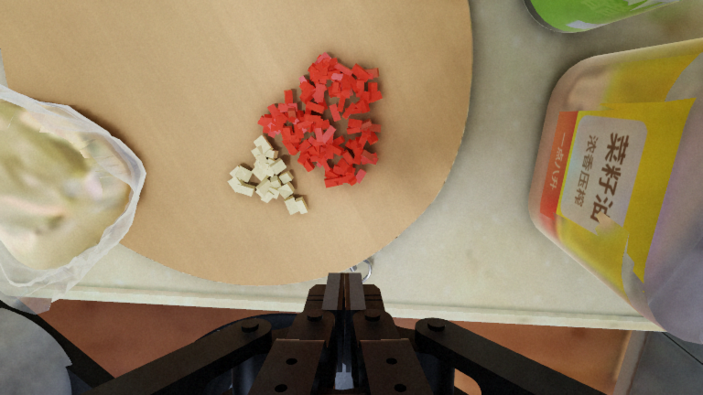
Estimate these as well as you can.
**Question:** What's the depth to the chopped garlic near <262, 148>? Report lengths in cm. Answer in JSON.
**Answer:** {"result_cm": 26.5}

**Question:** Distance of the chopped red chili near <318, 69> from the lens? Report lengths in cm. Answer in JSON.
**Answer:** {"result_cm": 25.2}

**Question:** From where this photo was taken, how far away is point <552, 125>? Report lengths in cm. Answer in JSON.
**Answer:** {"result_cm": 26.5}

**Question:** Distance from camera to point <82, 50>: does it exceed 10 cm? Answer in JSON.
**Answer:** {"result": true}

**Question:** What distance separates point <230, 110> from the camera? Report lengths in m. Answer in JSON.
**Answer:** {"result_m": 0.268}

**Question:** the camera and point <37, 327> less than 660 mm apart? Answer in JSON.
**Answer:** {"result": true}

